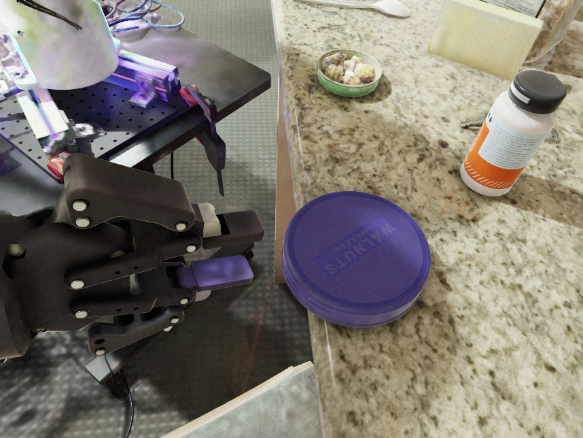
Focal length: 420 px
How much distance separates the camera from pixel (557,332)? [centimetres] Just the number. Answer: 30
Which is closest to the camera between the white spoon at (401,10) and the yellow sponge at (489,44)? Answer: yellow sponge
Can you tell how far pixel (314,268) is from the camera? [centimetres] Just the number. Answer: 30
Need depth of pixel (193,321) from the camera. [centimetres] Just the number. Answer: 132
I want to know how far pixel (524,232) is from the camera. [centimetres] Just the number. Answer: 36
